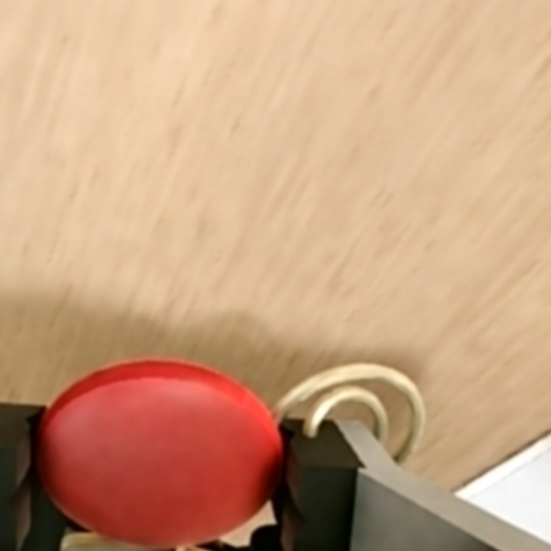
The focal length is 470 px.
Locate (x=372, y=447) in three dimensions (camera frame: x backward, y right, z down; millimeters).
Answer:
(-80, 13, 26)

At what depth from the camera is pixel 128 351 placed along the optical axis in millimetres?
142

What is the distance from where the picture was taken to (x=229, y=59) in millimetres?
107

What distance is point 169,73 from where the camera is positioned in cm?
10.5

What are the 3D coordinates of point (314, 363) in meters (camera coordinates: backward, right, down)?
(-0.155, 0.009, 0.027)

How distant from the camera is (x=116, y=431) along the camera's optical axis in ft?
0.221

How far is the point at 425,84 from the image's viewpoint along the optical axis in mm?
119

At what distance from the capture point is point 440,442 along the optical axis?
179 mm

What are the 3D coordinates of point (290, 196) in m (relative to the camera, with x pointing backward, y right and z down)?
(-0.127, 0.002, -0.021)

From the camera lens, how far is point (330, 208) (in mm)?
130

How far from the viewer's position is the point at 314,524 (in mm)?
74

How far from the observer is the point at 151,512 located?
75 millimetres
